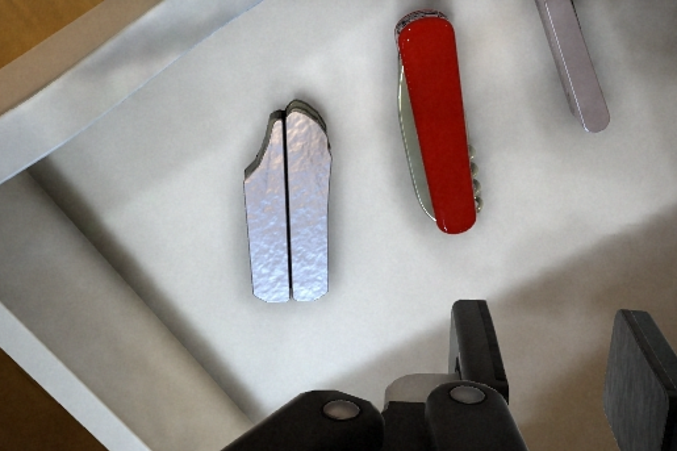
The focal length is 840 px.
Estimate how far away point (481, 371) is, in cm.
13.4
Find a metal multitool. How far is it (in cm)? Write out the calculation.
Position in the image: (284, 221)
Endpoints: (244, 199), (328, 201)
Span in the image = √((328 − 244)² + (201 − 199)²) = 84 px
Physical span ≈ 3.3 cm
Depth = focal length × physical span ÷ span in the image = 840 × 3.3 ÷ 84 = 33.0 cm
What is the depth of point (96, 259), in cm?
34.6
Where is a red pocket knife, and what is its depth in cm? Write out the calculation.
Position in the image: (431, 165)
Endpoints: (415, 11), (454, 233)
Span in the image = √((454 − 415)² + (233 − 11)²) = 225 px
Physical span ≈ 9.0 cm
Depth = focal length × physical span ÷ span in the image = 840 × 9.0 ÷ 225 = 33.6 cm
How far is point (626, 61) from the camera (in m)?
0.330
